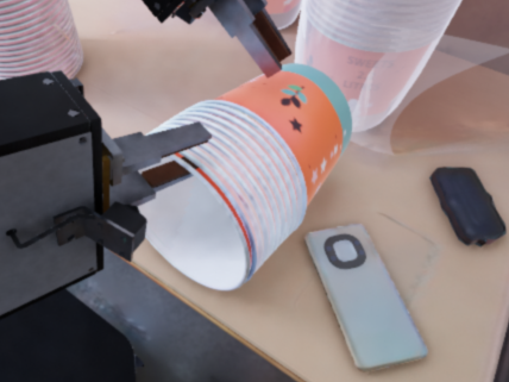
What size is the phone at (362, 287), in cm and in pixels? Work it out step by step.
True size ≈ 16.0 cm
Endpoints: (337, 226), (394, 365)
Size in pixels = √((394 − 337)² + (365 − 226)²) = 150 px
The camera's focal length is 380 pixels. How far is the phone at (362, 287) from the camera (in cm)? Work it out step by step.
Distance = focal length × true size ÷ size in pixels = 380 × 16.0 ÷ 150 = 40.5 cm
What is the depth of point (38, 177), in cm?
18.7
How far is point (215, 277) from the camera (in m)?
0.404
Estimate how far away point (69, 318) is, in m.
0.754
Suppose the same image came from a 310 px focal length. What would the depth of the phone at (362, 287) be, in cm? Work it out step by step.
Distance = focal length × true size ÷ size in pixels = 310 × 16.0 ÷ 150 = 33.1 cm
